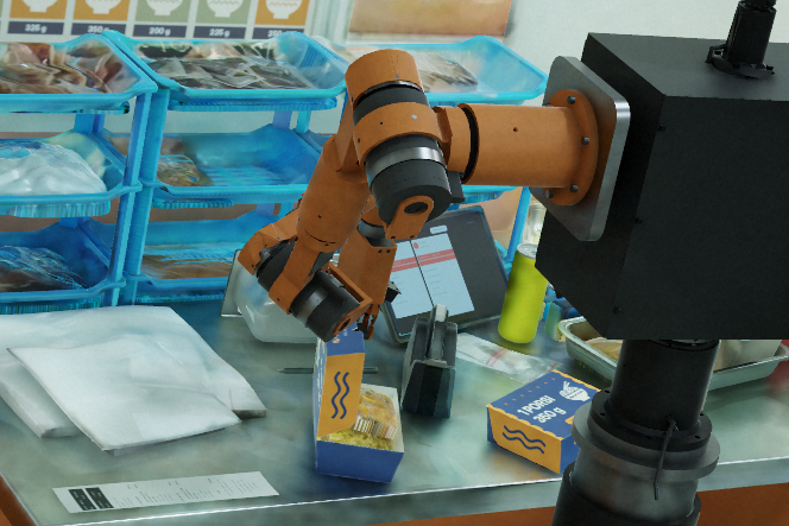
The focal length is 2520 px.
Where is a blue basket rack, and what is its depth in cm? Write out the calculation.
Pixel: (115, 68)
Endpoints: (14, 301), (17, 41)
Apparent size = sqrt((17 - 14)^2 + (301 - 41)^2) = 260 px
Physical size: about 33.8 cm
Distance = focal length * physical size / apparent size = 2520 * 33.8 / 260 = 327.6 cm
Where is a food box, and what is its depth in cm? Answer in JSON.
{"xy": [333, 385], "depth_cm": 294.2}
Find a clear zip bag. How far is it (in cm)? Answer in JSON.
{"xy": [468, 352], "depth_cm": 337.6}
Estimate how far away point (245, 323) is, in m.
3.347
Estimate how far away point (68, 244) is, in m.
3.391
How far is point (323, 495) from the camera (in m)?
2.951
